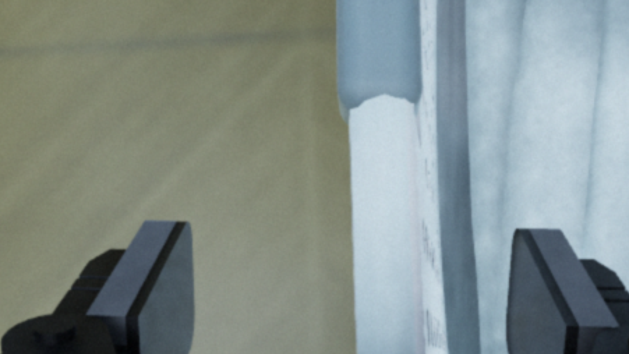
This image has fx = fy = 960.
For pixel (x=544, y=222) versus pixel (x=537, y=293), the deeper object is pixel (x=544, y=222).
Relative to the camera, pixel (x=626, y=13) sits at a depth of 11.3 in.
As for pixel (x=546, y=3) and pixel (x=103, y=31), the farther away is pixel (x=103, y=31).
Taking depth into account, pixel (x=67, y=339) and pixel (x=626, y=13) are 8.9 in apart.
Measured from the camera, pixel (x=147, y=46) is 14.1 in away.
